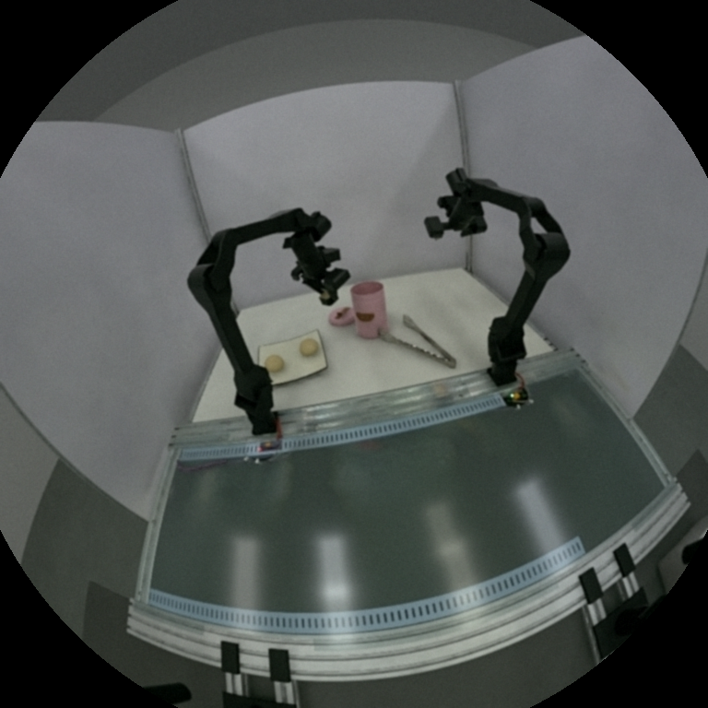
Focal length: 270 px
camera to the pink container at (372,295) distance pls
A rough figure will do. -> 77 cm
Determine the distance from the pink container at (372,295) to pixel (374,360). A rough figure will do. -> 19 cm
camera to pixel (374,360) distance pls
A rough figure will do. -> 77 cm
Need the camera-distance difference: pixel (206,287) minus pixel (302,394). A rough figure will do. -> -32 cm
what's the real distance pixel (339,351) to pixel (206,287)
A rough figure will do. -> 49 cm
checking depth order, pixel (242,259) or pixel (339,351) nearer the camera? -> pixel (339,351)
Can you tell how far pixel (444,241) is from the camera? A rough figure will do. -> 119 cm
